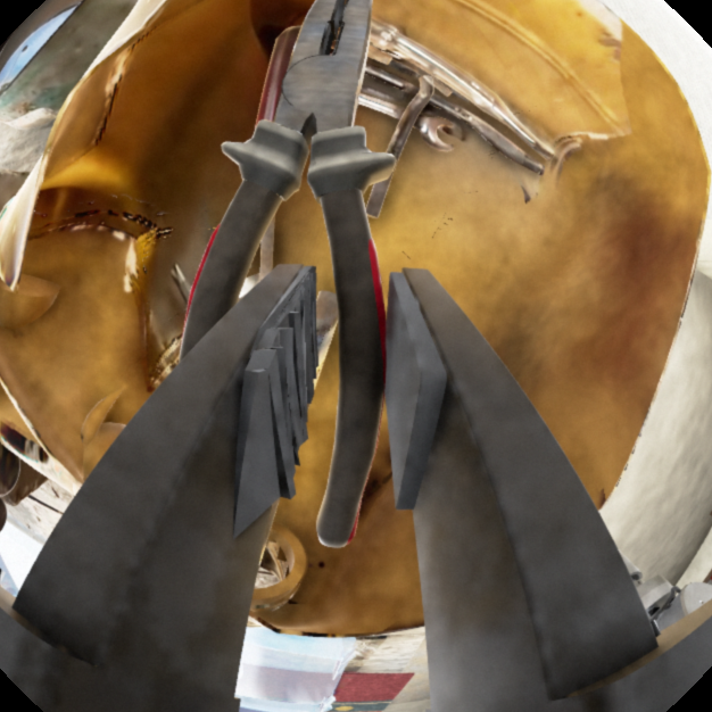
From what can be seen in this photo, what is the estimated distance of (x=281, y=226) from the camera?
147 millimetres

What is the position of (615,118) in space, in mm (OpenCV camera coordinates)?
(127, -116, 91)

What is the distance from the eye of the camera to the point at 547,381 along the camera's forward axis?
12.1cm

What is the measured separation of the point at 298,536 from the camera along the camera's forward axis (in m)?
0.146

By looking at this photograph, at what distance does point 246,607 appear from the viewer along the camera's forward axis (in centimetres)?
3.2

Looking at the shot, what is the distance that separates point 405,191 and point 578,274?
0.095m

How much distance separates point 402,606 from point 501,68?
9.73 inches

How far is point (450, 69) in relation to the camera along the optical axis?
0.116 meters

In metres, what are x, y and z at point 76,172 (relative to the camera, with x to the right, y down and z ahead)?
(-0.127, -0.084, 0.092)

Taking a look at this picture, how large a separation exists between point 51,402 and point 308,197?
0.152 metres

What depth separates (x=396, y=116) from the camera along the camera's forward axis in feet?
0.440

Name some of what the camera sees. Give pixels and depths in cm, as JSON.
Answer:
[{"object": "open-ended spanner", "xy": [430, 132], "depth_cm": 13.6}, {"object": "needle nose pliers", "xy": [341, 159], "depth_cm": 6.0}, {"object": "bent metal bar", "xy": [410, 110], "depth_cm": 12.7}]

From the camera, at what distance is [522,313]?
0.483ft

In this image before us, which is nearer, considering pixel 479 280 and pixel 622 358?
pixel 622 358

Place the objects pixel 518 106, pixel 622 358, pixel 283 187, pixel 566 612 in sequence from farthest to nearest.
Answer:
1. pixel 518 106
2. pixel 622 358
3. pixel 283 187
4. pixel 566 612

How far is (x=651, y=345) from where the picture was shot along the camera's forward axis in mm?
79

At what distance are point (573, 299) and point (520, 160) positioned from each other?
3.31 inches

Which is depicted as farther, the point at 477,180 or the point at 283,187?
the point at 477,180
